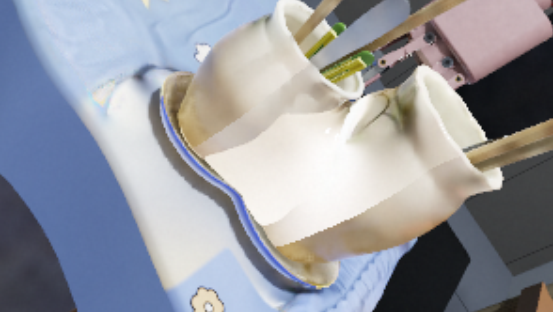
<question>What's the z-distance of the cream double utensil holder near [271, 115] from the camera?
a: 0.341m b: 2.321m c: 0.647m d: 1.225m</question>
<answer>a</answer>
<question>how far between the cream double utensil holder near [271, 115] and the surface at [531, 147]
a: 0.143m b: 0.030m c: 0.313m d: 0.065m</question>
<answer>a</answer>
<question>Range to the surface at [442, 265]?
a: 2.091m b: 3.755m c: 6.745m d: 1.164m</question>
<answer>d</answer>
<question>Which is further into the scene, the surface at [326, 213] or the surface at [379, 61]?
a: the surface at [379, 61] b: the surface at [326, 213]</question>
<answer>a</answer>
